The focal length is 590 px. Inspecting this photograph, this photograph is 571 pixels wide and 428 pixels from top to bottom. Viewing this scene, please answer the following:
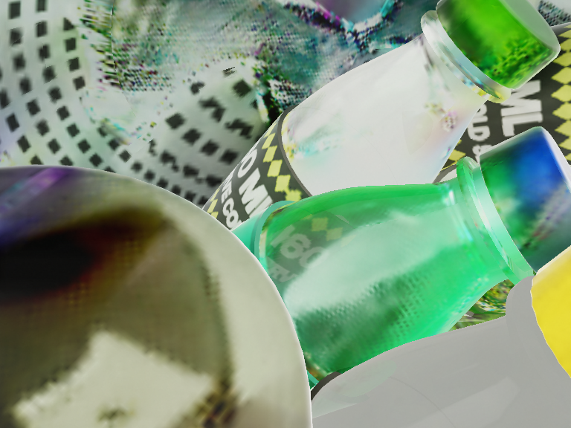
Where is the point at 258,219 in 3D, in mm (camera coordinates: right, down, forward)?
(-6, 1, 140)

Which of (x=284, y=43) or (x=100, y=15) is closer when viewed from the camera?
(x=100, y=15)

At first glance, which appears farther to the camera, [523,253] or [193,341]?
[523,253]

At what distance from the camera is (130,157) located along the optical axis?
20.4cm

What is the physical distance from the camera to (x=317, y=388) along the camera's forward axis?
0.400ft

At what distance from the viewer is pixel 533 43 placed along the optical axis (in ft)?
0.430

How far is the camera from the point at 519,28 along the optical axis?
0.424 ft

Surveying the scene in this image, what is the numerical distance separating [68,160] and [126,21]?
4.8 centimetres

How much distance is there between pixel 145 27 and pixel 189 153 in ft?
0.169

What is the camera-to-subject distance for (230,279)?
0.252 ft

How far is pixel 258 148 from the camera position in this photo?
175mm

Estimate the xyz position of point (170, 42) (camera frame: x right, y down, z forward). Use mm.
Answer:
(-36, -53, 182)

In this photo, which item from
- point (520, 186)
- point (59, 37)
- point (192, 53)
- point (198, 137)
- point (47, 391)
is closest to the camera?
point (47, 391)

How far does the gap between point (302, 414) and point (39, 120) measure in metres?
0.139

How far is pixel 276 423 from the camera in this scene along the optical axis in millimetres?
66

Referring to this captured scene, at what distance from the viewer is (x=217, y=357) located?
70 millimetres

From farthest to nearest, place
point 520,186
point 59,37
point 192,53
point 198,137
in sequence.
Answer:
point 198,137 → point 192,53 → point 59,37 → point 520,186

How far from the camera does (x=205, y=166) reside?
22.0 cm

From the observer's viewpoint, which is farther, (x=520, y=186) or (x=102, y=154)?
(x=102, y=154)

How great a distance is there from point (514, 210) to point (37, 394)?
8.6 cm

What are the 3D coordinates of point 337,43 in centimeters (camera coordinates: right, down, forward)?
(1.8, -5.8, 19.9)

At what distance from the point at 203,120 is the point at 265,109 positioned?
22 mm
